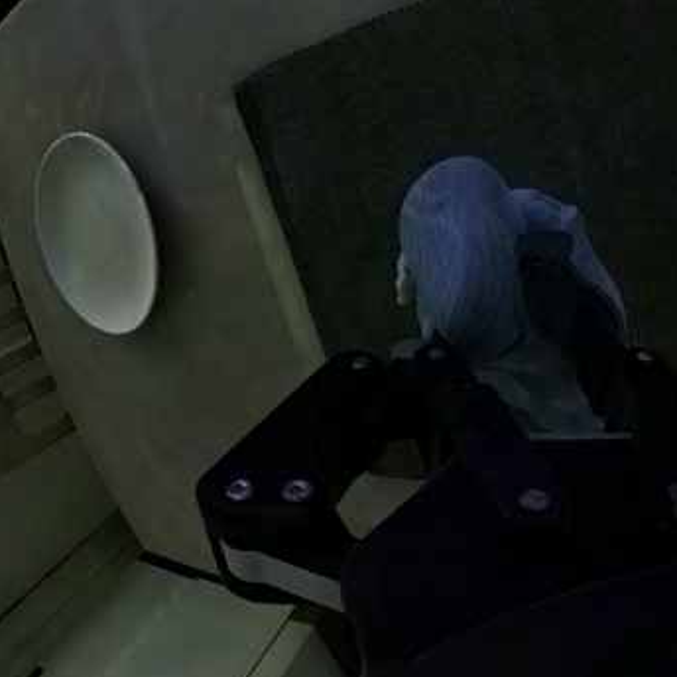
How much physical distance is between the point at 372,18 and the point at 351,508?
403mm

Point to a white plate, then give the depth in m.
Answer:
(85, 209), 0.457 m

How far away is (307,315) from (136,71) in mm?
253

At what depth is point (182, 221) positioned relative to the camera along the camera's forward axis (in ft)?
1.37

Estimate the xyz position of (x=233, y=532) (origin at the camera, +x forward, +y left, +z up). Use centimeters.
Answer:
(8.2, 1.8, -3.2)

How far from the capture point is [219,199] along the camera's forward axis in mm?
390

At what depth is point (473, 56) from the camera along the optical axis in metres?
0.26

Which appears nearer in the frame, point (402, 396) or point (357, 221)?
point (402, 396)

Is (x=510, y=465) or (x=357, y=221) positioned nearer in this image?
(x=510, y=465)

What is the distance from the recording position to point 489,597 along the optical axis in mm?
64

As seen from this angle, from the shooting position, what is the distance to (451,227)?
12.5cm

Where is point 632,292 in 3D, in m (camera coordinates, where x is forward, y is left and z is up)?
(0.271, -0.172, 0.026)

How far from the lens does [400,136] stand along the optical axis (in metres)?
0.30

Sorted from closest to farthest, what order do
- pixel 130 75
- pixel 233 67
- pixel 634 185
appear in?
pixel 634 185 → pixel 233 67 → pixel 130 75

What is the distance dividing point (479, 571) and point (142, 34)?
17.48 inches

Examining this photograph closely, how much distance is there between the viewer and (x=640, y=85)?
0.22m

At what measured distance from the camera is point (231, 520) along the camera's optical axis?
81 millimetres

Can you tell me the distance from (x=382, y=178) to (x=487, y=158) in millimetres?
68
